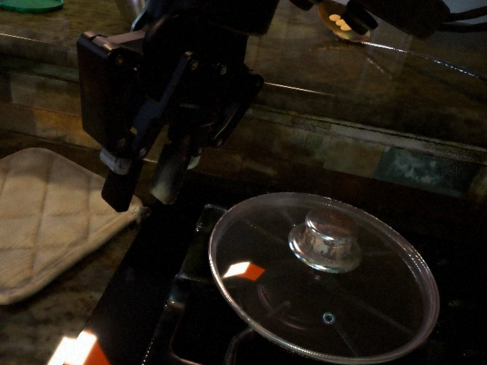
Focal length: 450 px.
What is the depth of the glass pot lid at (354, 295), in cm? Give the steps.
Physical size ≈ 18.6 cm
Edge pixels: (215, 225), (430, 333)
Size in the image = sqrt((430 - 215)^2 + (333 - 225)^2) = 241 px
Depth = focal length * physical size / size in the image = 450 * 18.6 / 241 = 34.7 cm
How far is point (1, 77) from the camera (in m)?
0.615
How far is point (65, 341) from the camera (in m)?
0.375
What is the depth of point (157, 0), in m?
0.228
